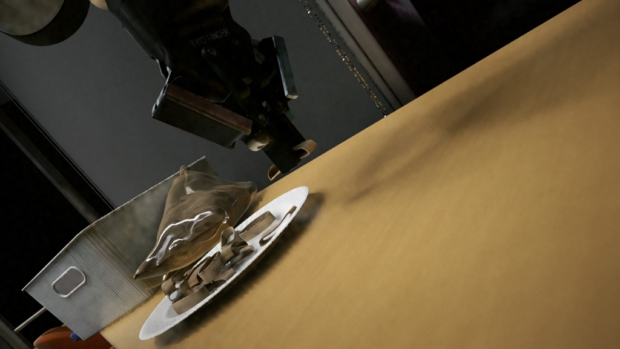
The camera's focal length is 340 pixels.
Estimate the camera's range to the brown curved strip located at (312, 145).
About 264 mm
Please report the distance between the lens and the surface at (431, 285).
About 132 mm
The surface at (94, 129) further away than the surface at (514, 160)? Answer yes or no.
Yes
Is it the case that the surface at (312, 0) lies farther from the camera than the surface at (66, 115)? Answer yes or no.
No
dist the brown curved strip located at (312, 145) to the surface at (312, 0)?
About 399 mm
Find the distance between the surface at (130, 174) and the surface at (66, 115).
About 440 mm
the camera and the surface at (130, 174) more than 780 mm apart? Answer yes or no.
Yes
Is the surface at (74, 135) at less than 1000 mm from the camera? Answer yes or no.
No
